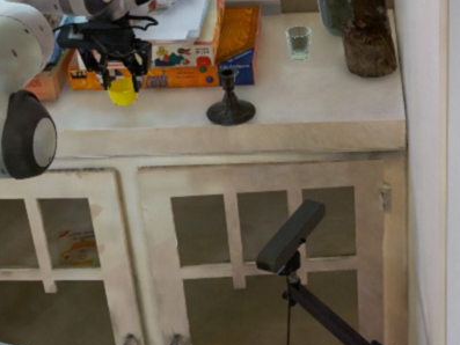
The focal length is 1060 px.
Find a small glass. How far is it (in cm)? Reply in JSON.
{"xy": [294, 35], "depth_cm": 220.3}
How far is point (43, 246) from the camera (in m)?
2.169
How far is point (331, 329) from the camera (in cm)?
165.6
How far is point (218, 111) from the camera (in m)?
2.010
